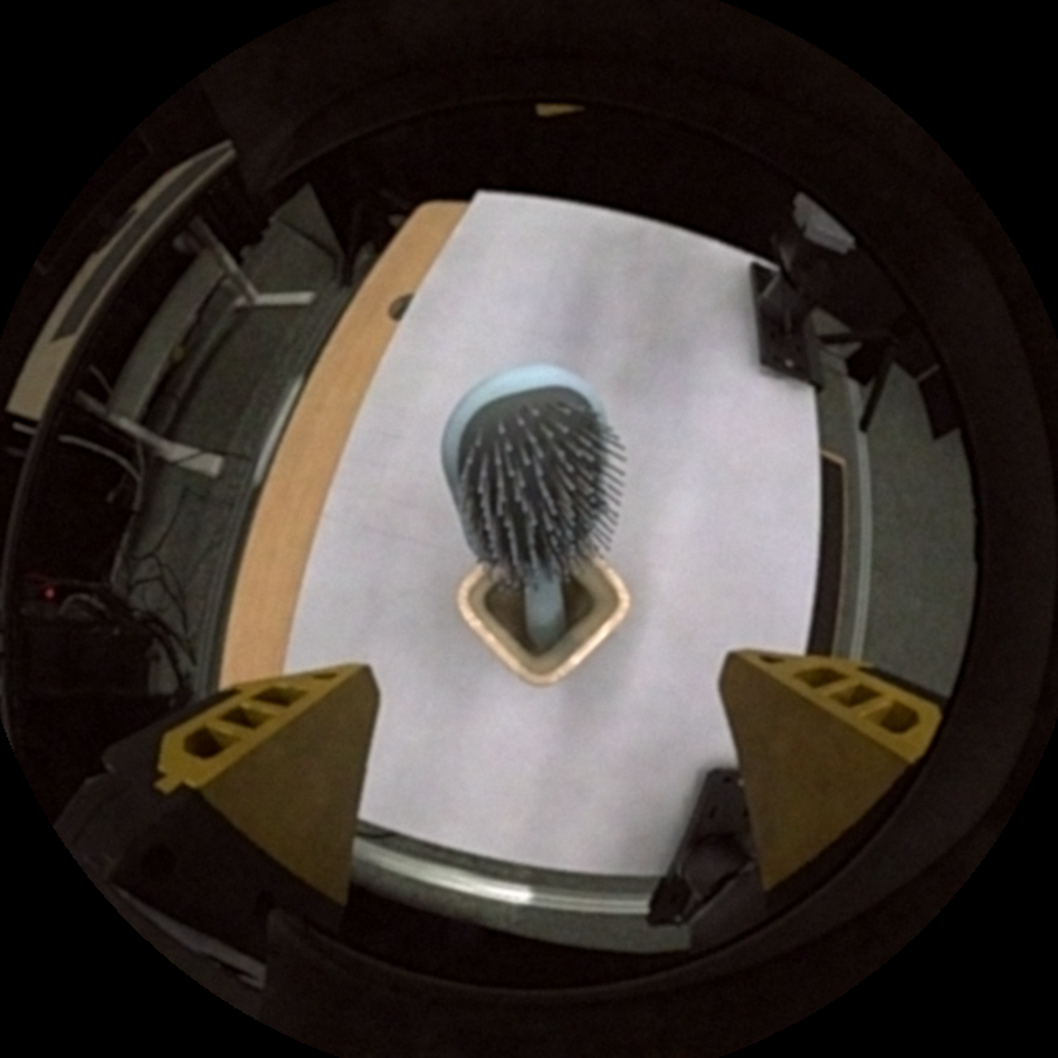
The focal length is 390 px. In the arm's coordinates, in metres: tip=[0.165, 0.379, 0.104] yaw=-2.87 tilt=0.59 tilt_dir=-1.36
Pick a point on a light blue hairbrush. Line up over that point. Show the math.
Light blue hairbrush: at (534, 485)
Spot straight below the gripper: (532, 631)
Offset right in the image ≈ 0.000 m
Offset up in the image ≈ 0.067 m
Image right, in the arm's axes = (cos(yaw), sin(yaw)) = (cos(-2.87), sin(-2.87)) = (-0.963, -0.268)
Image up, in the arm's axes = (-sin(yaw), cos(yaw)) = (0.268, -0.963)
Move = offset right × image right + offset up × image up = 0.000 × (-0.963, -0.268) + 0.067 × (0.268, -0.963) = (0.018, -0.065) m
Target = tip + move = (0.165, 0.379) + (0.018, -0.065) = (0.183, 0.314) m
Length of the move = √(0.018² + (-0.065)²) = 0.067 m
Lined up to begin with (within 0.02 m)? 0.067 ≥ 0.02, so no
